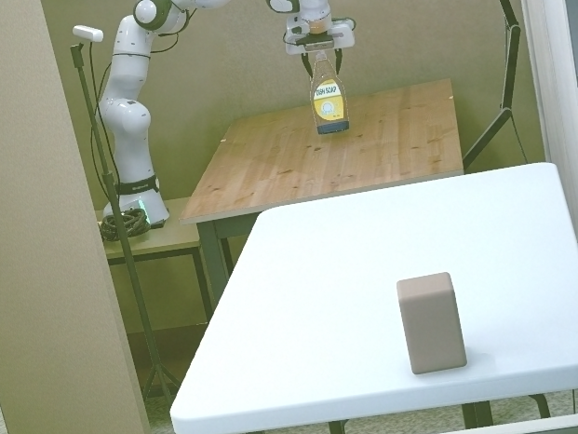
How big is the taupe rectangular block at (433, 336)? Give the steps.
Actual size ≈ 15.8 cm
Endpoints: (422, 275), (440, 370)
Size in the image = sqrt((440 - 422)^2 + (370 - 275)^2) = 97 px
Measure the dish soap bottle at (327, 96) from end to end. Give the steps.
Actual size ≈ 22.1 cm
Endpoints: (321, 58), (334, 133)
Size in the image = sqrt((334 - 321)^2 + (133 - 58)^2) = 76 px
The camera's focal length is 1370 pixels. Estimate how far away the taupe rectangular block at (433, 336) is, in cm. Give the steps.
Depth = focal length * actual size / size in the image = 1370 * 15.8 / 97 = 223.2 cm
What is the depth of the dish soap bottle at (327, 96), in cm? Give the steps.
Depth = focal length * actual size / size in the image = 1370 * 22.1 / 76 = 398.4 cm
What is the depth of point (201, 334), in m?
4.463
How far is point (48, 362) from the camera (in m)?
3.601
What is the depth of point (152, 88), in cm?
467.3
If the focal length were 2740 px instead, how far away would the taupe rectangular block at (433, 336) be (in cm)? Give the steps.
Depth = focal length * actual size / size in the image = 2740 * 15.8 / 97 = 446.3 cm
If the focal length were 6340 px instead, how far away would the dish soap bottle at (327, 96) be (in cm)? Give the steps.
Depth = focal length * actual size / size in the image = 6340 * 22.1 / 76 = 1843.6 cm
